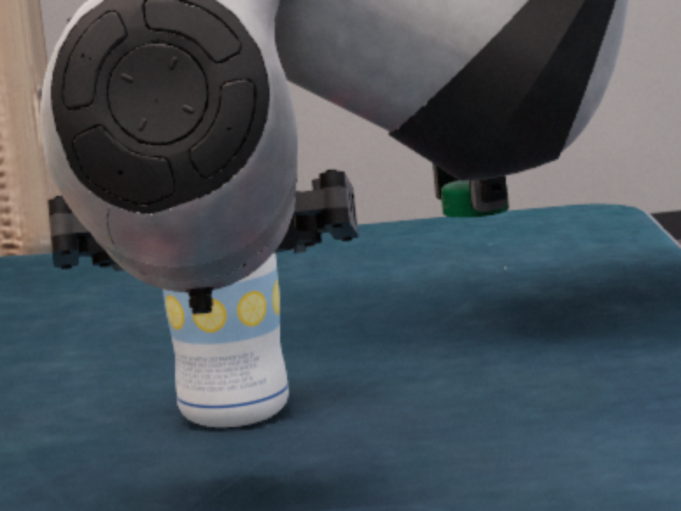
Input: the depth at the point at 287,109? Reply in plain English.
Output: It's roughly 21.0 inches from the lens.
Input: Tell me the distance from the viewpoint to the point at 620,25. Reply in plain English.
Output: About 22.4 inches.
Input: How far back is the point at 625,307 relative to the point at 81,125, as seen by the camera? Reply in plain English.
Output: Just about 23.1 inches.
